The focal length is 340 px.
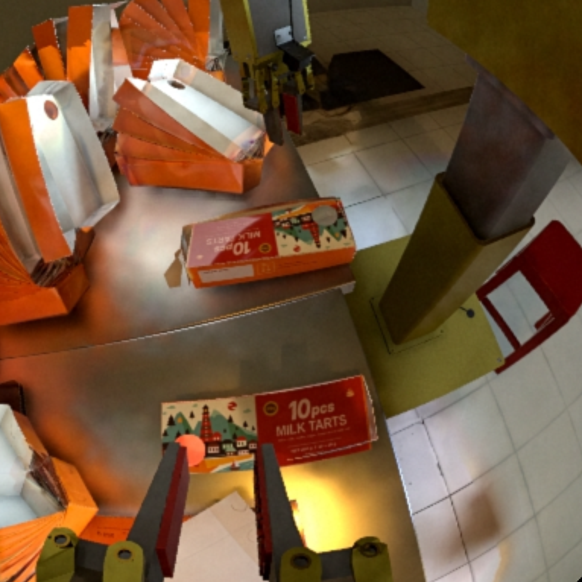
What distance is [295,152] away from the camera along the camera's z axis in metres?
0.62

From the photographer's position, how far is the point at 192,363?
18.21 inches

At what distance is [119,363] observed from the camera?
461 millimetres

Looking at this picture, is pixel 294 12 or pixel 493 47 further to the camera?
pixel 294 12

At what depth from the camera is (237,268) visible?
0.47 meters

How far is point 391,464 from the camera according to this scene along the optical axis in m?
0.40

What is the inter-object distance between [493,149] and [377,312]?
2.099ft

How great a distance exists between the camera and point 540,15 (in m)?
0.17

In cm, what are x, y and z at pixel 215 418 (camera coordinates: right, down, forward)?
(-8.4, 15.4, 37.7)

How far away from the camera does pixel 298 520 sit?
1.171 feet

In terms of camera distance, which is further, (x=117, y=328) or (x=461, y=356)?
(x=461, y=356)

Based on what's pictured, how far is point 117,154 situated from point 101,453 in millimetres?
507

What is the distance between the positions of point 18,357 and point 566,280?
1324 millimetres

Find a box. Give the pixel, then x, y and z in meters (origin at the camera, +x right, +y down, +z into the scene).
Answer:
[295, 426], at (0.010, 0.159, 0.378)

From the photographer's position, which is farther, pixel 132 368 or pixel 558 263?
pixel 558 263

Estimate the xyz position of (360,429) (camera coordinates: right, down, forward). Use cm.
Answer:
(8.7, 16.6, 38.0)

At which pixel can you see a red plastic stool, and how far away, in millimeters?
(567, 278), 770 millimeters

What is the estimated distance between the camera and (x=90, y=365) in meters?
0.46

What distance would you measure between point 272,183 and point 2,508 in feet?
2.24
